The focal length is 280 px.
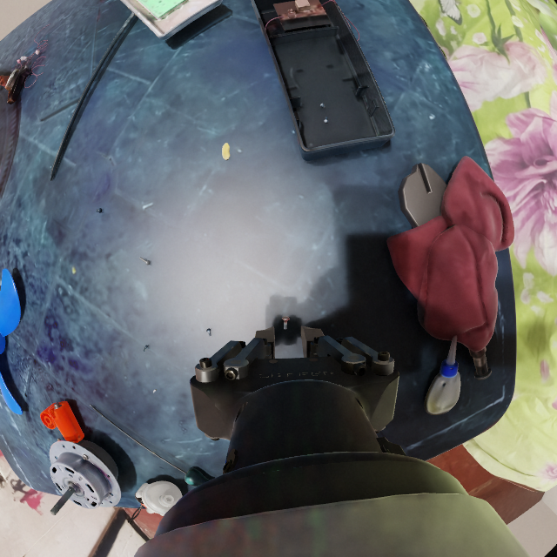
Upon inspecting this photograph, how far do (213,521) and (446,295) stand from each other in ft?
0.68

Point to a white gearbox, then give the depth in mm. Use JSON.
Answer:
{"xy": [154, 494], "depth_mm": 212}

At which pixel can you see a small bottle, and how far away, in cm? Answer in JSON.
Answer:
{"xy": [443, 401], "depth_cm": 20.7}

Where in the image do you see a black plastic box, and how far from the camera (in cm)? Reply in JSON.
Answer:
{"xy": [350, 98], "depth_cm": 20.7}

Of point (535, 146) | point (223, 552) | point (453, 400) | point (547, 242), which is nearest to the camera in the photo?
point (223, 552)

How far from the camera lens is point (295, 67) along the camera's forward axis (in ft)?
0.68

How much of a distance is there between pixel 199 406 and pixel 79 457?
9.42 inches

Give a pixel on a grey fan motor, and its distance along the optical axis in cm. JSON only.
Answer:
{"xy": [77, 482], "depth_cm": 18.4}

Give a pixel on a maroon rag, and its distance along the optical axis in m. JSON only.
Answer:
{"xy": [452, 299], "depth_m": 0.179}

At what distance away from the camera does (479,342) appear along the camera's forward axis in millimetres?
187

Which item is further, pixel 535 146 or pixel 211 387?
pixel 535 146

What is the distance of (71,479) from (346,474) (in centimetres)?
32.7

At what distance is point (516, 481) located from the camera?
0.57 metres

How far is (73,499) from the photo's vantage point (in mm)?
184

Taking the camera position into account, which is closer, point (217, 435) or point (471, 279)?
point (217, 435)

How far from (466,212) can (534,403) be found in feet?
2.64

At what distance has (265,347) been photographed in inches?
6.25

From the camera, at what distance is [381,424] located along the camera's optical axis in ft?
0.35

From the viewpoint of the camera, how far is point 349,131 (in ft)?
0.69

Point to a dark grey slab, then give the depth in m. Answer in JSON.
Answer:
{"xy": [419, 190], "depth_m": 0.205}

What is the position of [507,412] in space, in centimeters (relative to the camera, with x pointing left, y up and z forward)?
(-75.6, -44.1, 64.2)

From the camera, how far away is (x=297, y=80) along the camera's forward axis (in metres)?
0.21

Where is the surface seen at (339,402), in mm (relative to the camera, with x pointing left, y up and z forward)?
(-18, -36, 76)
